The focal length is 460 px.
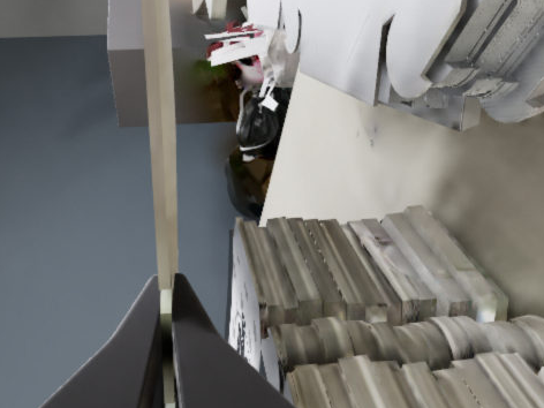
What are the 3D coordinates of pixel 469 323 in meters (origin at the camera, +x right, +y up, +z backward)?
(0.101, -0.062, -0.261)

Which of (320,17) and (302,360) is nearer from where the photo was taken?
(302,360)

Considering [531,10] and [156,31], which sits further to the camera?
[531,10]

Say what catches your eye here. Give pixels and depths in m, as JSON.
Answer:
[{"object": "flattened cardboard box", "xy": [528, 72], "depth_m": 0.173}]

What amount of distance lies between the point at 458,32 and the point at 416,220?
0.629ft

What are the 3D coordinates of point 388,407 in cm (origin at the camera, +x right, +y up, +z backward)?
(4.7, -8.4, -20.3)

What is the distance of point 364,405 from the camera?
0.668 feet

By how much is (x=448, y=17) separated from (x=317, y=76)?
12.2cm

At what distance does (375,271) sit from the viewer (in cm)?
31.5

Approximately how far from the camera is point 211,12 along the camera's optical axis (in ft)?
4.515

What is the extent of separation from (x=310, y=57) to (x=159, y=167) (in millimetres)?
227

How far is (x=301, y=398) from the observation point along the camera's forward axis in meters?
0.202

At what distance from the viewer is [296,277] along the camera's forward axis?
0.301 m

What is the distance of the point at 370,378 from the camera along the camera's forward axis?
0.703 ft

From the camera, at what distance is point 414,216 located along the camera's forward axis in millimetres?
336

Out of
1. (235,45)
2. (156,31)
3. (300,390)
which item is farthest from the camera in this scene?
(235,45)

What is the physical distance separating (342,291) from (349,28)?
0.492 feet

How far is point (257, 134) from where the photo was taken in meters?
1.925
